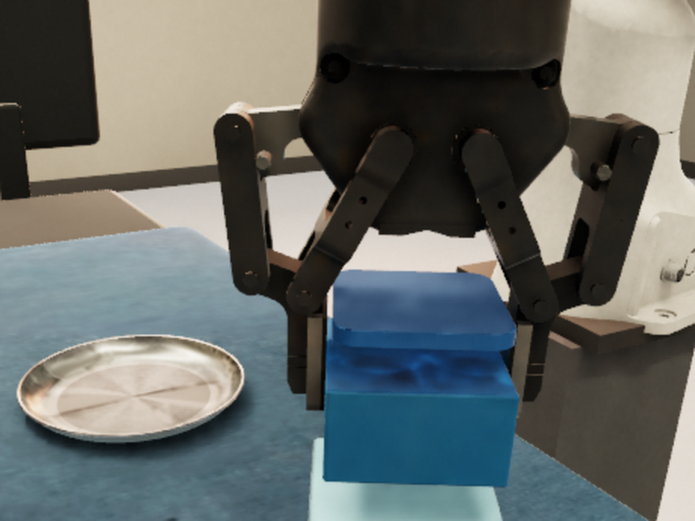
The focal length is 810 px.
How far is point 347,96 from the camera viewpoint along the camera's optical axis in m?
0.25

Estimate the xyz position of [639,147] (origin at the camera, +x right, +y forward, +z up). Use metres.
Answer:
(0.089, 0.255, 0.034)

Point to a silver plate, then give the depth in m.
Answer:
(94, 402), 0.491 m

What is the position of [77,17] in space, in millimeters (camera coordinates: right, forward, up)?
(-552, 1689, 495)

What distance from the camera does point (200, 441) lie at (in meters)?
0.45

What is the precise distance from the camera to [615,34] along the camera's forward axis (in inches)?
22.64

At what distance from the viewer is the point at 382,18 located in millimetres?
224

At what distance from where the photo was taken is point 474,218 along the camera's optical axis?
0.26 m

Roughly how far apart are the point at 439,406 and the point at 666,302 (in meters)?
0.45

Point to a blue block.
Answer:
(430, 424)

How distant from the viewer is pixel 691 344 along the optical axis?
673 mm

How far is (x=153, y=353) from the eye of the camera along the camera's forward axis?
555 millimetres

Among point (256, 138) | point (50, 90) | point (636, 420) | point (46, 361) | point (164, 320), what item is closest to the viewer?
point (256, 138)

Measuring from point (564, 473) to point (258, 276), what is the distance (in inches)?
9.86

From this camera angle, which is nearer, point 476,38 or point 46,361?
point 476,38

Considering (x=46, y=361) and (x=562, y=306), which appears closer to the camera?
(x=562, y=306)

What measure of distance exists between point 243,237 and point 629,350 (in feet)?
1.50

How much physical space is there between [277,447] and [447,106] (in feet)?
0.85

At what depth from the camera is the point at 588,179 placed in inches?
10.50
